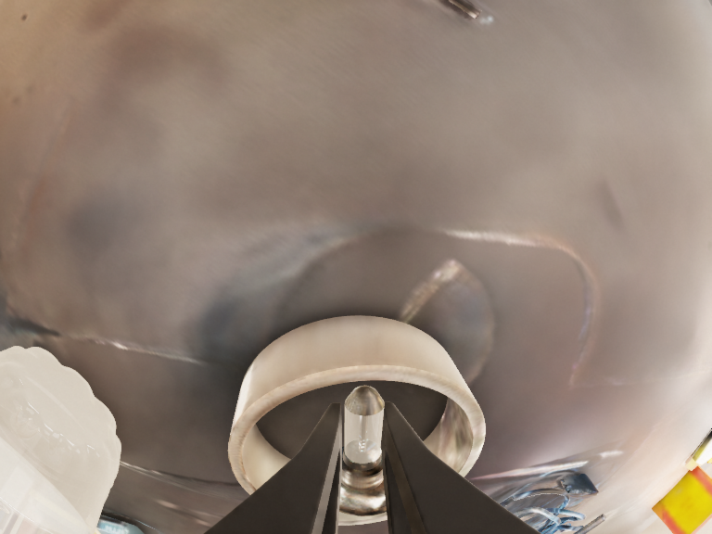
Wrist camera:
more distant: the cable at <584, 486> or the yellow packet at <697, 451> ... The yellow packet
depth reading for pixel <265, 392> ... 3.4 inches
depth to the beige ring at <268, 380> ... 3.6 inches
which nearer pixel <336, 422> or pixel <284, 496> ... Pixel <284, 496>
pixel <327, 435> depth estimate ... 3.1 inches
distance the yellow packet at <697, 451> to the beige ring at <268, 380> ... 21.9 inches
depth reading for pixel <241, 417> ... 3.5 inches
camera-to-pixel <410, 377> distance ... 3.5 inches
